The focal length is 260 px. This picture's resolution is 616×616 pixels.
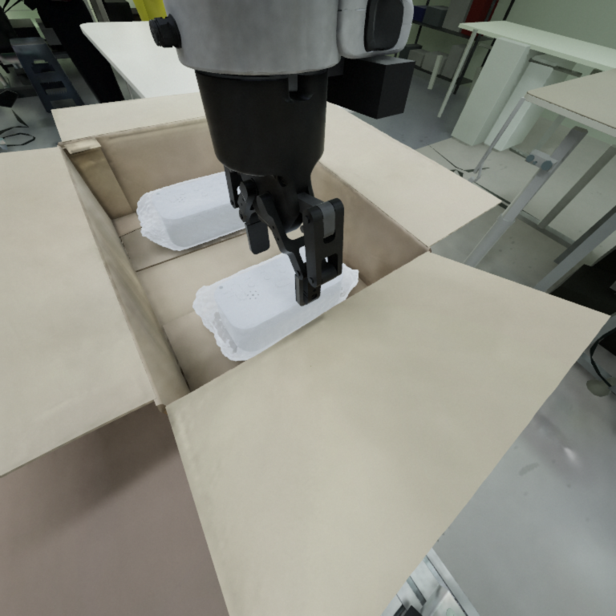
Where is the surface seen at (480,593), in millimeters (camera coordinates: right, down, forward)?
(559, 922, 838)

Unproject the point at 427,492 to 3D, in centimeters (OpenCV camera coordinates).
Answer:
(4.8, 7.4, 10.4)

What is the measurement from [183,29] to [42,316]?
0.185 metres

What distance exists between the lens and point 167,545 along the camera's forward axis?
0.196 m

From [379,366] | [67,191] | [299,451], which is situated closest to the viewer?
[299,451]

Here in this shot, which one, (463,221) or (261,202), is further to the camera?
(463,221)

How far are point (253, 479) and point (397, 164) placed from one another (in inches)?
13.96

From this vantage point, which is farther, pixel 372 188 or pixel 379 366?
pixel 372 188

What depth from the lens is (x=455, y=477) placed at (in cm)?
10.7

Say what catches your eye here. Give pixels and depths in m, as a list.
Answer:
- white elongated block (172, 222): 0.317 m

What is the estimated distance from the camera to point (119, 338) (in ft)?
0.563

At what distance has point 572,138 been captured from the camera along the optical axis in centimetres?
92.0

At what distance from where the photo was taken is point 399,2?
0.452ft

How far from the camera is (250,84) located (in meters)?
0.125

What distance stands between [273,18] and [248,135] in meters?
0.047

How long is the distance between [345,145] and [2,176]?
1.212 ft

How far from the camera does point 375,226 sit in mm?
291

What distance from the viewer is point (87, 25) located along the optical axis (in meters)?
1.060
